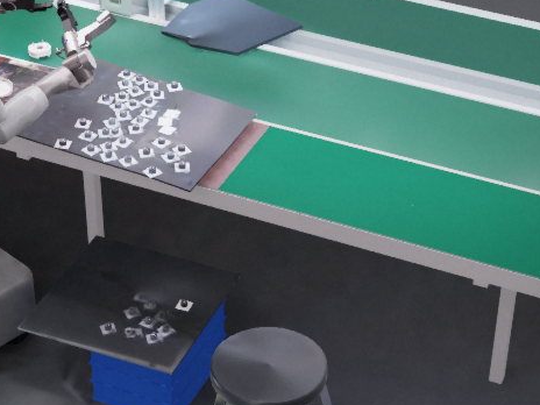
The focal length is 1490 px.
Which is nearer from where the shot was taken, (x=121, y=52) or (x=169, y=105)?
(x=169, y=105)

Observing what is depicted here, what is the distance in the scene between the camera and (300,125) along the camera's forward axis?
4.538 m

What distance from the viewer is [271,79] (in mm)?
4750

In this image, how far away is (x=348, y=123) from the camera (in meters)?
4.546

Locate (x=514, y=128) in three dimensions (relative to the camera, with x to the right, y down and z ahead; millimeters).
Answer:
(747, -225, 4538)

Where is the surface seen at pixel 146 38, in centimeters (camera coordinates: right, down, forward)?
(-40.9, -54.0, 494.8)

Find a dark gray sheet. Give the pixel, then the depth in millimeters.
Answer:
[208, 135], 4392 millimeters

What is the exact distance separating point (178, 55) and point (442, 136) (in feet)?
3.085

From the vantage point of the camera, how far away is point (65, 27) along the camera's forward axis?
14.643 ft

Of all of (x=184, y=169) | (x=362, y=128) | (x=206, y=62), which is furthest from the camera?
(x=206, y=62)

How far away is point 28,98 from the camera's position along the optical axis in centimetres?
423.6

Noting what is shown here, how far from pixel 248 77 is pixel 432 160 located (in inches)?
28.03

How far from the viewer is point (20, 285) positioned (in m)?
4.676

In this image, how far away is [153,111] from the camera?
4486mm

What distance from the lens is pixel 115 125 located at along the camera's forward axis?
4.416 meters

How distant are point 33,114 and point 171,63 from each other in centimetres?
71.2

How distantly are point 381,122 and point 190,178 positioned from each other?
681 millimetres

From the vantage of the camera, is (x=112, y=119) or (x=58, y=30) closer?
(x=112, y=119)
